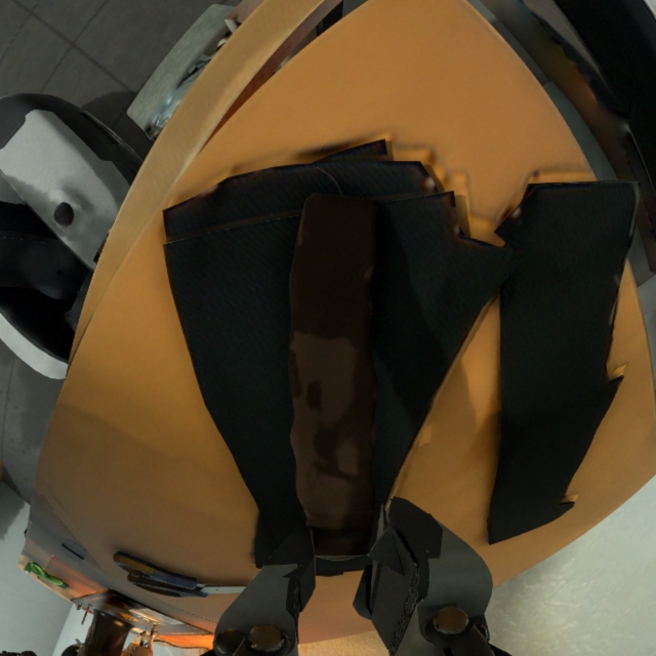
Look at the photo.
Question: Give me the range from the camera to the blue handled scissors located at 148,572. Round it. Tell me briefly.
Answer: 21 centimetres or so.

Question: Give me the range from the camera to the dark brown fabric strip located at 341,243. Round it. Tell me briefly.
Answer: 9 centimetres or so.

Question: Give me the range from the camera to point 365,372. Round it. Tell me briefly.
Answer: 9 centimetres or so.

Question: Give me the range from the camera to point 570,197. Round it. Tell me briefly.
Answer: 10 centimetres or so.

